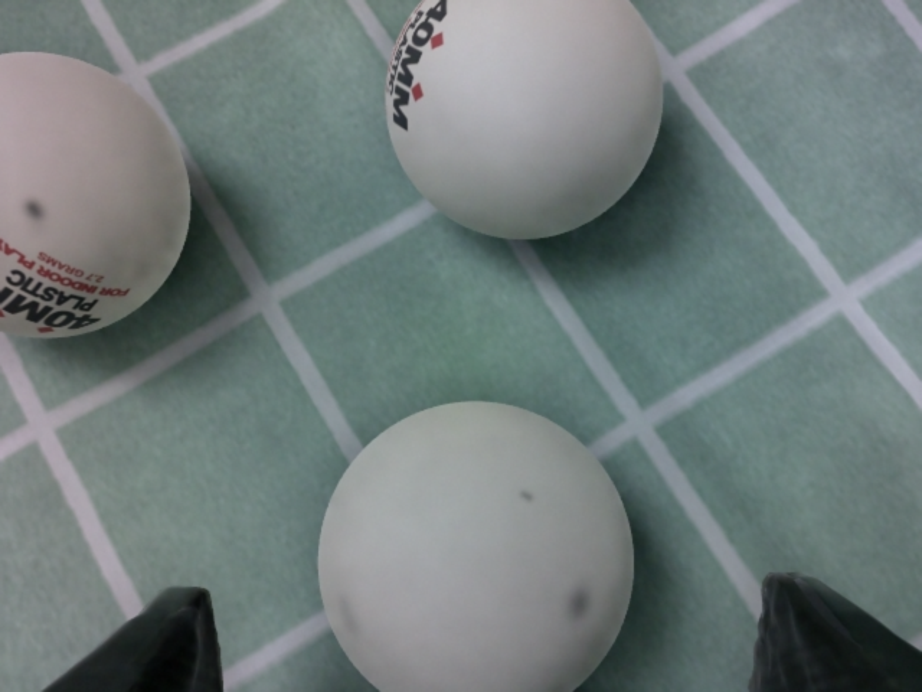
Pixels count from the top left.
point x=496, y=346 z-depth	15.5 cm.
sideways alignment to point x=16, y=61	Left by 6.3 cm.
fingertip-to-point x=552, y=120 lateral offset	Right by 0.7 cm.
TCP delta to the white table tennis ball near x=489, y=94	Left by 0.1 cm, up by 6.3 cm and forward by 2.7 cm.
